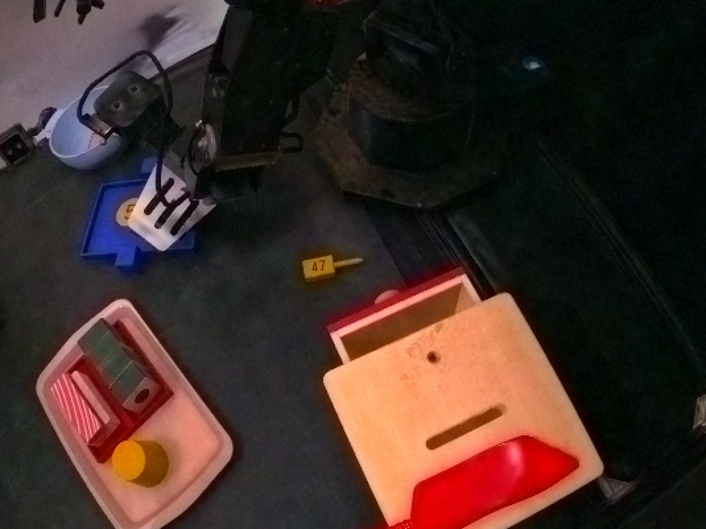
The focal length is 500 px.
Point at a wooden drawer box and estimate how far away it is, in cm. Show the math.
Location: (408, 370)
Endpoints: (365, 475), (560, 381)
Apparent span = sqrt((560 - 365)^2 + (475 - 381)^2) = 216 px
True span: about 14.9 cm
Depth = focal length * true span / apparent span = 500 * 14.9 / 216 = 34.5 cm
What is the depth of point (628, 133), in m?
0.407
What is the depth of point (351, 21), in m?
0.616
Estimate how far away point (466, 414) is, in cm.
33.1
